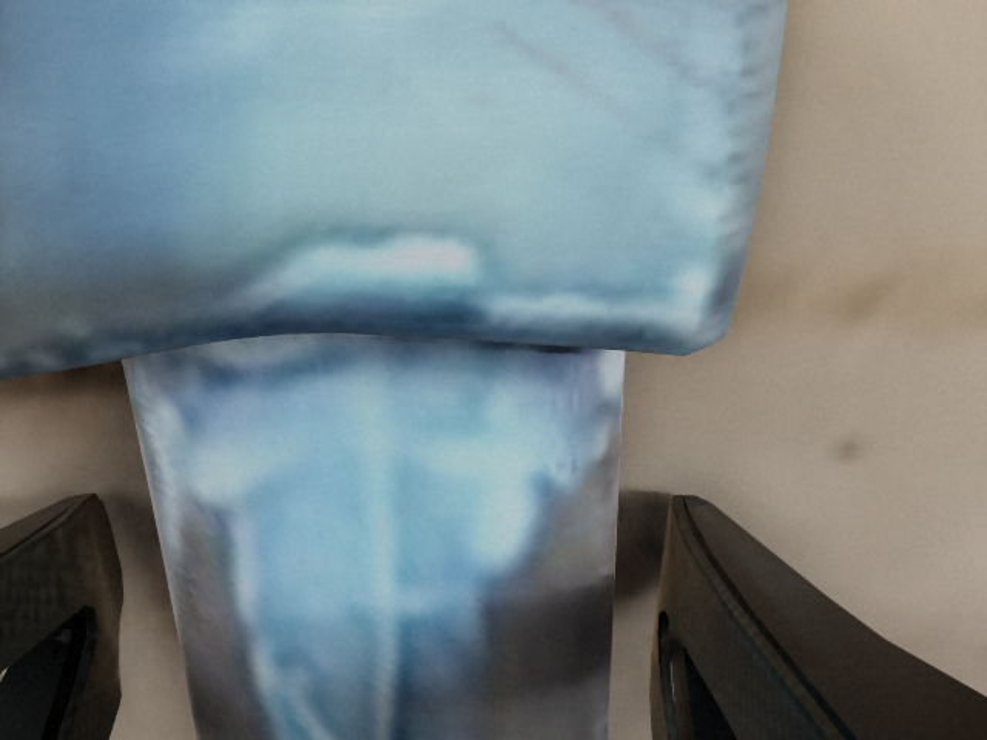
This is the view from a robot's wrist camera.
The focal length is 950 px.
distance, fingertips to the spot at x=19, y=404	0.040 m
the spot at x=43, y=503 side relative to gripper (left/right)	Left
estimated depth of the spot at x=43, y=503	0.105 m
